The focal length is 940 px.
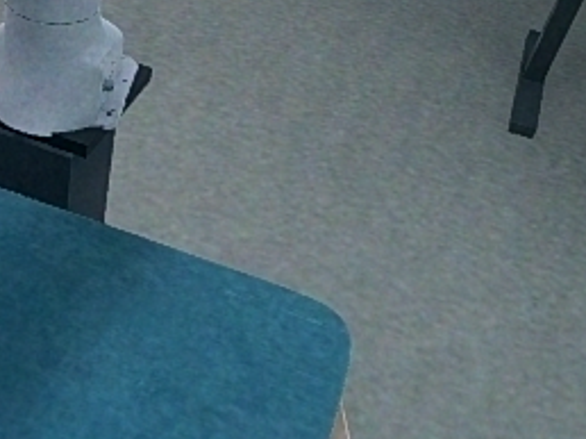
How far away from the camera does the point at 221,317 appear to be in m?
0.960

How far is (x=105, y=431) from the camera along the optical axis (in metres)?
0.816

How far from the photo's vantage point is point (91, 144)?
111.5cm

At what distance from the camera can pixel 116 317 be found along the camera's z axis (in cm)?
92.5

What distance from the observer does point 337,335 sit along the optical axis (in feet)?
3.211

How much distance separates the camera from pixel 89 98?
3.634 ft

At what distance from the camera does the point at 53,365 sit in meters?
0.859

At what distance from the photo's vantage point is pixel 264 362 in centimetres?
92.6

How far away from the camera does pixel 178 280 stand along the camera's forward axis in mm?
985
